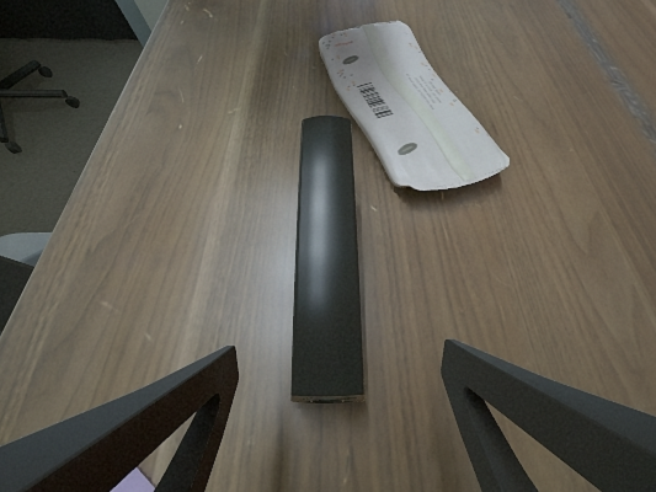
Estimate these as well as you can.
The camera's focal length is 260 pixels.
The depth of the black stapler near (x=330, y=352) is 11 centimetres.
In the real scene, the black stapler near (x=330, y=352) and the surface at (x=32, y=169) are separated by 193 centimetres, point to point.
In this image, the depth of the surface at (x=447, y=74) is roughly 25 centimetres.
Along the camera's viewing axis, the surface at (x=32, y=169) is 132 centimetres out.
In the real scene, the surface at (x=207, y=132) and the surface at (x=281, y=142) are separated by 6 centimetres, point to point.
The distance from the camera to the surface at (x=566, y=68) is 25 centimetres.
